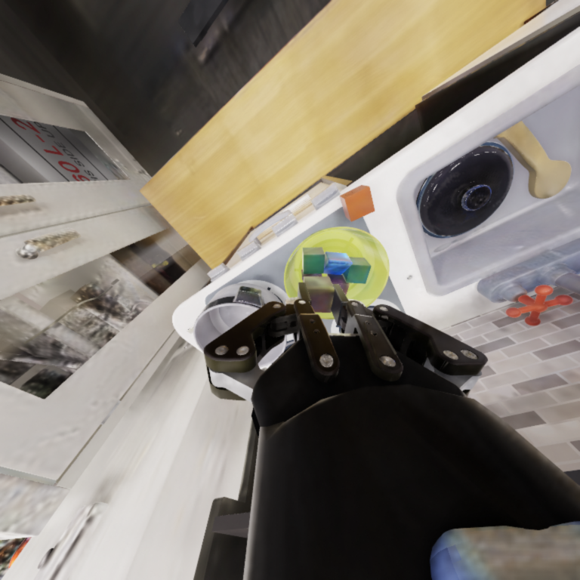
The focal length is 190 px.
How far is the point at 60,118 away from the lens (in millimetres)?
673

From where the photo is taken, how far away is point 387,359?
0.253 ft

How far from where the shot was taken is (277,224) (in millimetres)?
281

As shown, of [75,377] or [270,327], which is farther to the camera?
[75,377]

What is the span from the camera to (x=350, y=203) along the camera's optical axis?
0.191m

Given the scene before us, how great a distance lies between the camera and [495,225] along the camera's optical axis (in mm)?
289

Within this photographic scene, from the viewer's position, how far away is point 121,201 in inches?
28.65

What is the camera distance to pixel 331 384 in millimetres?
71

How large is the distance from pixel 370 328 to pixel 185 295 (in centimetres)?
83.5

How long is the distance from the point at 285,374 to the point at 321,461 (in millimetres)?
41

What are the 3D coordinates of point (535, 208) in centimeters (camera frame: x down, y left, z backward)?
(-11.8, -35.7, -27.0)

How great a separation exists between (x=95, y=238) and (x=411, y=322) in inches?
33.60

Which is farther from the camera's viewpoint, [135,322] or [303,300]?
[135,322]

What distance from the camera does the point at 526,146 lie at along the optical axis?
23.3cm

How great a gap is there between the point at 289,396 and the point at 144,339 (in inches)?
26.90

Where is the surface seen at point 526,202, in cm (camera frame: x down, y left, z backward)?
(-13.0, -35.1, -27.5)

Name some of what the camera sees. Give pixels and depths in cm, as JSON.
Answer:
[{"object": "blue block", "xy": [337, 260], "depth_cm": 21.8}, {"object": "red tap handle", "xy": [565, 300], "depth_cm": 20.9}, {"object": "orange cube", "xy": [353, 206], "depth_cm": 19.2}, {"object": "sink basin", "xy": [556, 118], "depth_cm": 22.6}, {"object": "spoon", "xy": [535, 160], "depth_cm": 24.0}]

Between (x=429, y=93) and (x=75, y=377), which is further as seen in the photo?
(x=429, y=93)
